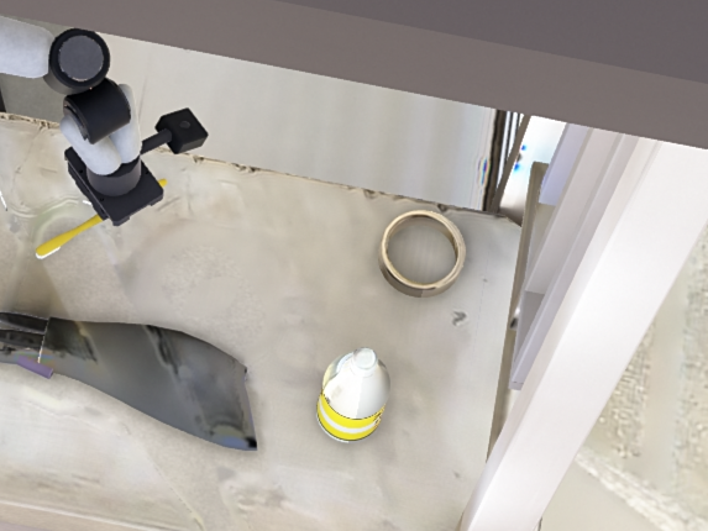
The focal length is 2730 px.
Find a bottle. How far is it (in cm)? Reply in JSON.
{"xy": [354, 413], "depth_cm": 283.9}
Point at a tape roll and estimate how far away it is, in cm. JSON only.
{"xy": [396, 277], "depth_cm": 299.1}
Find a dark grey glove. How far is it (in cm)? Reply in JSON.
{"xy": [152, 384], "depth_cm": 292.0}
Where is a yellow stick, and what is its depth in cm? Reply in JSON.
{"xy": [58, 242], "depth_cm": 295.8}
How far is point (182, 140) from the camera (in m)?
2.904
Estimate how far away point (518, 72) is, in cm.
113.1
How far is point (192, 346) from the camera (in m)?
2.944
